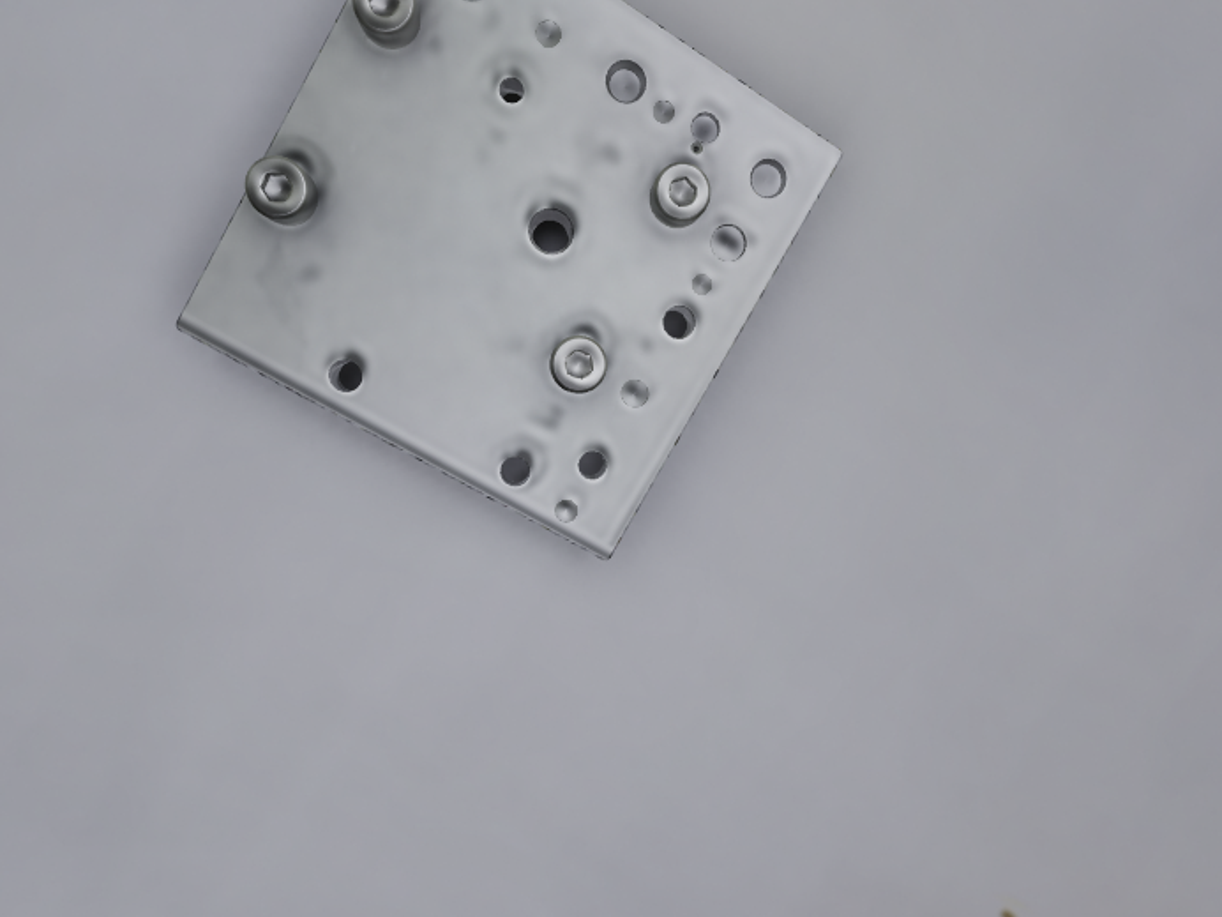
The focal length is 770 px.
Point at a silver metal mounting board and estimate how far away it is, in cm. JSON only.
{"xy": [394, 271], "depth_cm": 18.0}
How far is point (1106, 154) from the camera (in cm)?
23.2
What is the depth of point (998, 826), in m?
0.259
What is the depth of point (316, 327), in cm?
17.9
